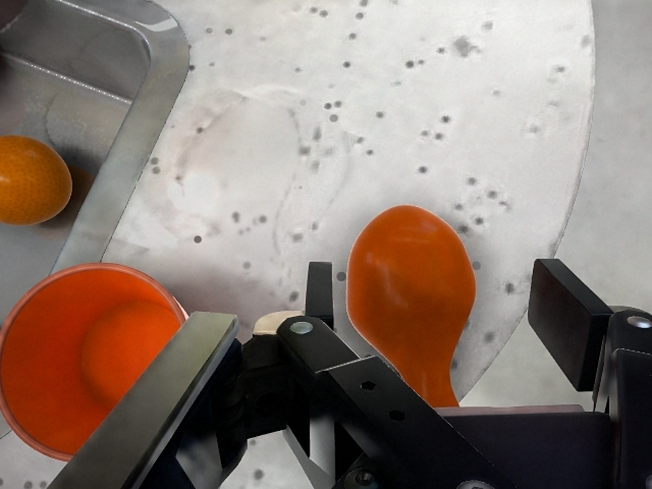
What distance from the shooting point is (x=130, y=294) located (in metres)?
0.202

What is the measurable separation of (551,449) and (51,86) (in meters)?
0.303

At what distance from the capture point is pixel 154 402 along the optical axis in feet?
0.294

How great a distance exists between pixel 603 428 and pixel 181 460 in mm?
69

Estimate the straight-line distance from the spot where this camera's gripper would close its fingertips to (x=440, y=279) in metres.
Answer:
0.016

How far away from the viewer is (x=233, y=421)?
11.6 centimetres

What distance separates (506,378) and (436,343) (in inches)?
24.32

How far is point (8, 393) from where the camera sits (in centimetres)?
17.1

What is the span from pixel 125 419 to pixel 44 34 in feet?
0.793

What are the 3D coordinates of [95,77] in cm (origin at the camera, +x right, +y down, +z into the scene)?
(-11.8, -8.5, 29.3)

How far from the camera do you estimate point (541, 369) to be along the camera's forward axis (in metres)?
0.750

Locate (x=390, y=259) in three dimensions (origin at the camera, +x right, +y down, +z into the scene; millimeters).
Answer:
(21, 5, 185)

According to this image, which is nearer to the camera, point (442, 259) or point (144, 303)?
point (442, 259)

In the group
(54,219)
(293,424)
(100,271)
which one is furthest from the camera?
(54,219)

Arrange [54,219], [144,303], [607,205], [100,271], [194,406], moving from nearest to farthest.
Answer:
[194,406], [100,271], [144,303], [54,219], [607,205]

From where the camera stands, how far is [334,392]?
9.4 cm

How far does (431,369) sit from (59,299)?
12.3 centimetres

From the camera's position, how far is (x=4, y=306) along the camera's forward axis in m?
0.282

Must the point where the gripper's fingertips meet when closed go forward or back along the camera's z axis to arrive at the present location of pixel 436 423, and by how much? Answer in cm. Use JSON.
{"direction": "back", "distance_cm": 8.7}

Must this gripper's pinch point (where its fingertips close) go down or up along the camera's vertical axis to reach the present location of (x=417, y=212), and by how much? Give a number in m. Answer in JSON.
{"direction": "up", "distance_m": 0.021}

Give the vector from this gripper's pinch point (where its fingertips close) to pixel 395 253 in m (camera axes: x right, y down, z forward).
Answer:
(-0.008, -0.007, 0.014)

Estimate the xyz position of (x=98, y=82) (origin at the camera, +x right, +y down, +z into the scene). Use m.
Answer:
(-0.118, -0.084, 0.297)

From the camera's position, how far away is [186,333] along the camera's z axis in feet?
0.359

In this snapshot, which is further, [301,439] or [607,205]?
[607,205]

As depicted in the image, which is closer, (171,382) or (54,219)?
(171,382)

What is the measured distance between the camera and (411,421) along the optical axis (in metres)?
0.084

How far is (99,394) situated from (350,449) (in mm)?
136
